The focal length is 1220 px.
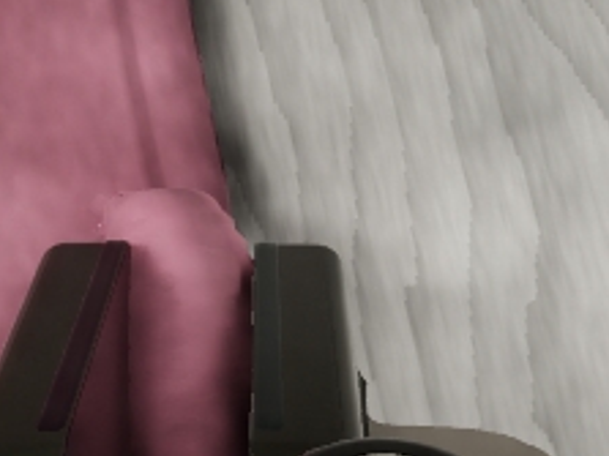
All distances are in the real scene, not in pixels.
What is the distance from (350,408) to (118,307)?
0.026 meters

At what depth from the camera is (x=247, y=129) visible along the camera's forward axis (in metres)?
0.122

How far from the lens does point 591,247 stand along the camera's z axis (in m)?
0.117

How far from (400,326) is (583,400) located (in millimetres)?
18

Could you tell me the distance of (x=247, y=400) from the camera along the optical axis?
3.61 inches

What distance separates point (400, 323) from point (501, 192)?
0.016 metres

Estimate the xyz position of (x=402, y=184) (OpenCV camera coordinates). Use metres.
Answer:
(0.010, -0.004, 0.120)

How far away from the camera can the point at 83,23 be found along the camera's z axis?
0.116 meters

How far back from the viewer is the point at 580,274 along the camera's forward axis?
116mm

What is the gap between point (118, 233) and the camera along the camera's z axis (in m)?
0.104

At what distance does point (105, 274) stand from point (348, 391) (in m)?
0.025

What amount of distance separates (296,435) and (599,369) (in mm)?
54

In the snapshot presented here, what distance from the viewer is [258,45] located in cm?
12.4

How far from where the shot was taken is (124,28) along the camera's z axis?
11.7 centimetres

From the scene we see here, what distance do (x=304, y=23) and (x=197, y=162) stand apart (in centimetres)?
1.9

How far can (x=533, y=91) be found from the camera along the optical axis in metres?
0.120

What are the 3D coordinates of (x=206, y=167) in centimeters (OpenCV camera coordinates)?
(-0.9, -0.6, 11.6)

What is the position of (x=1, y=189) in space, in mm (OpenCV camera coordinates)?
(-27, -3, 109)
